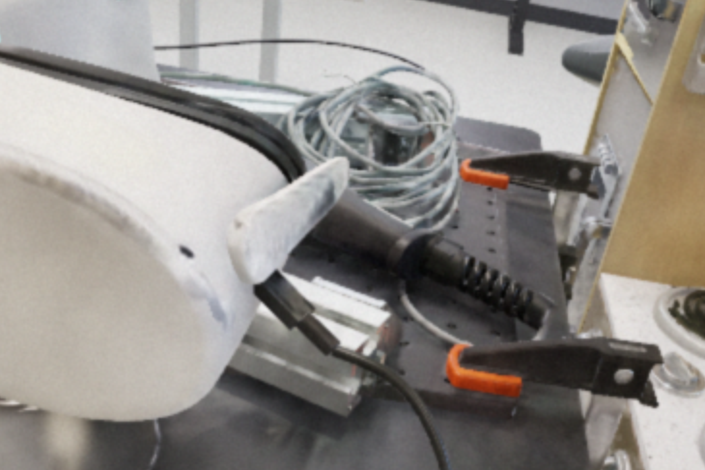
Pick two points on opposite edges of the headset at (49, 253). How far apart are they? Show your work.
Actual size ≈ 11.8 cm
Edge pixels: (6, 400), (106, 67)
Size in pixels = √((106 − 6)² + (400 − 67)²) = 348 px
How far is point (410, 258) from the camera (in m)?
0.460
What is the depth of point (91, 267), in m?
0.235
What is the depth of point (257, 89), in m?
0.765
